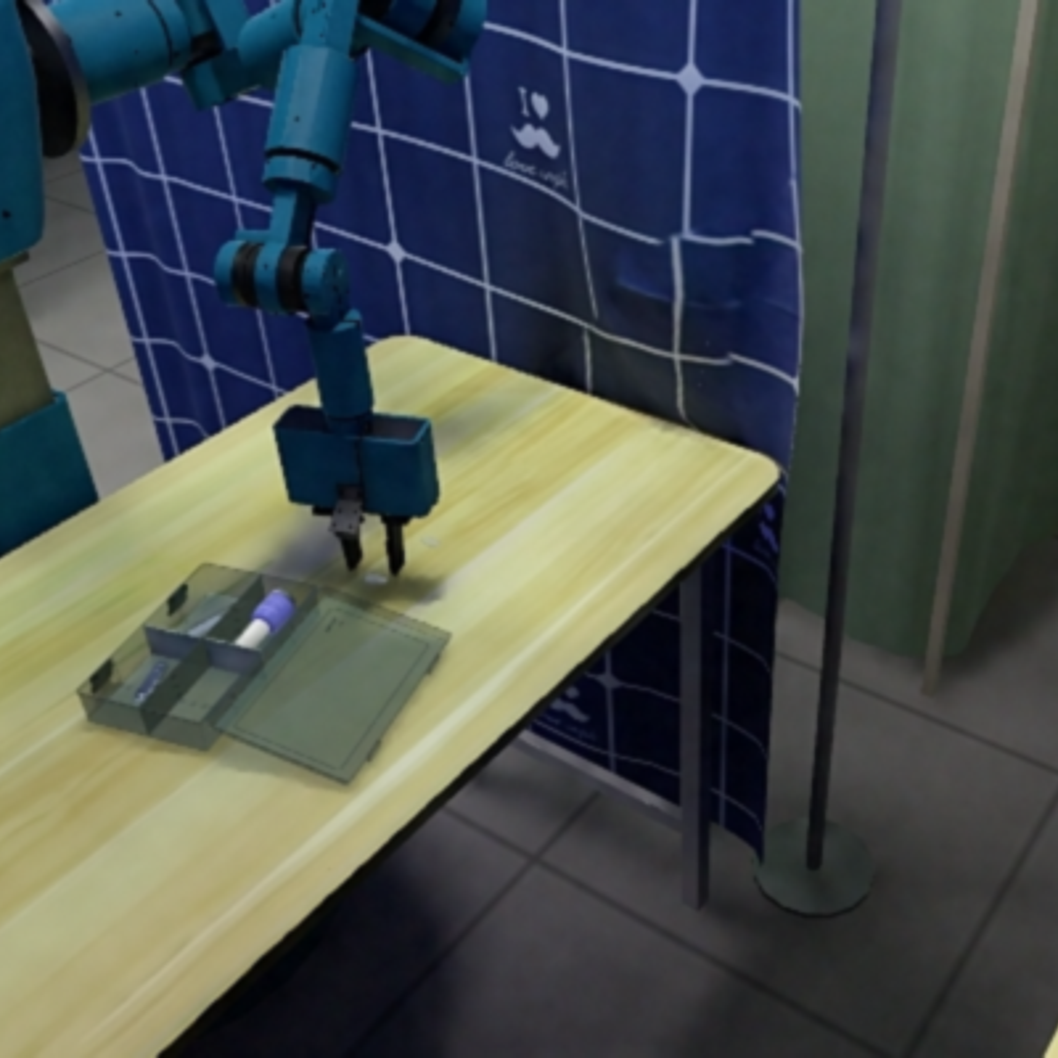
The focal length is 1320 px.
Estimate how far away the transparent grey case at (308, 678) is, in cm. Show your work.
Real span ≈ 27.2 cm
Opposite edges: (129, 635), (406, 702)
Span in pixels = √((406 − 129)² + (702 − 635)²) = 285 px
Depth = focal length × real span ÷ span in pixels = 1320 × 27.2 ÷ 285 = 126.0 cm
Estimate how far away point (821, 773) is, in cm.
181.4
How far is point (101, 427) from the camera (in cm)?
300.1
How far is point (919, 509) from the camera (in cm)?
208.6
